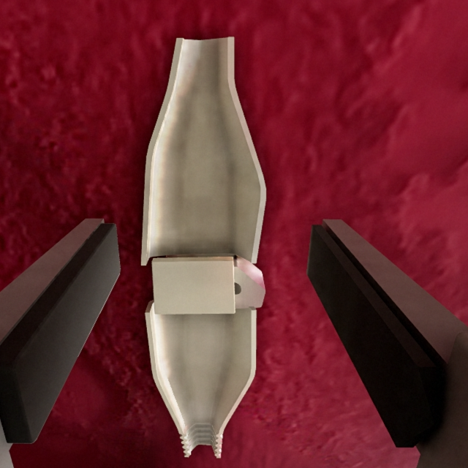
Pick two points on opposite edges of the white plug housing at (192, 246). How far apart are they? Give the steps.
Actual size ≈ 3.0 cm
Edge pixels: (141, 246), (258, 247)
Size in the image = √((258 − 141)² + (247 − 246)²) = 117 px
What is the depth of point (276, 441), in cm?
13.9
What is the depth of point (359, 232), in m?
0.107
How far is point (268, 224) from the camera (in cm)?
10.6
